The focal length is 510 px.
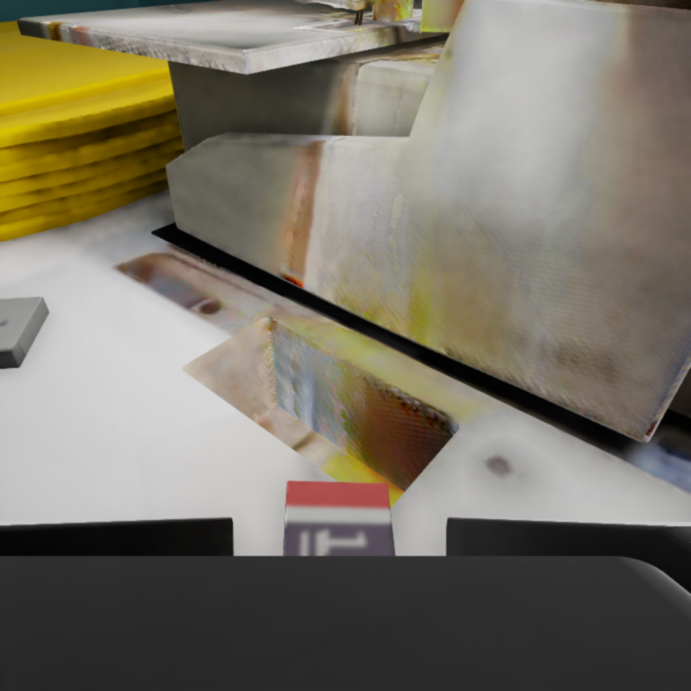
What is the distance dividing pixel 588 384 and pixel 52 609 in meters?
0.133

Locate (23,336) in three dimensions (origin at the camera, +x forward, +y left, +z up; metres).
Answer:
(0.170, 0.108, 0.003)

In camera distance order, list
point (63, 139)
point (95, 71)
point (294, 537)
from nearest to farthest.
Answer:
point (294, 537)
point (63, 139)
point (95, 71)

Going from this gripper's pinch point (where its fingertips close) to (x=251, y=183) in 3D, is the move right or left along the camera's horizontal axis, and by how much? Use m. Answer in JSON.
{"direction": "left", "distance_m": 0.033}

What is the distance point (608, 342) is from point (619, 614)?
0.111m

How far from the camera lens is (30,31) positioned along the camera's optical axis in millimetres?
176

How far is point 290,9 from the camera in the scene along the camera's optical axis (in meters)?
0.199

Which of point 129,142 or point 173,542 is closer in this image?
point 173,542

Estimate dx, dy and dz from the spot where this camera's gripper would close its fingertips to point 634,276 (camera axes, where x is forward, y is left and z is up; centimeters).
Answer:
(0.5, -6.7, 6.0)

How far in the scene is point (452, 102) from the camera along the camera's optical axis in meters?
0.129

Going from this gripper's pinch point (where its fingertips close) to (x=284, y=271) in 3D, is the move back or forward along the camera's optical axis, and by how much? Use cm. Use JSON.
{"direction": "forward", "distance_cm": 8.2}

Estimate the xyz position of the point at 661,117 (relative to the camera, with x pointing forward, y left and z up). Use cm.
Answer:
(10.4, -6.5, 4.7)

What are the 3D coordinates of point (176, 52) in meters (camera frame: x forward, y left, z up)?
(0.135, 0.045, 0.078)

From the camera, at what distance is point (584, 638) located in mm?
27

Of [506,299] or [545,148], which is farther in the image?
[506,299]

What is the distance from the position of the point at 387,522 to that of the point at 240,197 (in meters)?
0.135

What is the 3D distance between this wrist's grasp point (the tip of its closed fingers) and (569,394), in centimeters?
7.6

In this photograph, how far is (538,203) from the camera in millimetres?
122

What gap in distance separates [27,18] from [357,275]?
147 millimetres

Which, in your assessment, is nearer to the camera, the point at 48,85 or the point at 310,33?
the point at 310,33

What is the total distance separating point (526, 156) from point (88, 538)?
11.7 centimetres

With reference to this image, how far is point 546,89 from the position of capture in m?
0.116

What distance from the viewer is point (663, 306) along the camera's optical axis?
0.376 ft

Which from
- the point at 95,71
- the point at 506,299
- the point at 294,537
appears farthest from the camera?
the point at 95,71

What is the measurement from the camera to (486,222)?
13.2 centimetres

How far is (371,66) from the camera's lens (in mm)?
151

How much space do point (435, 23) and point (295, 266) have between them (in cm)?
8.8
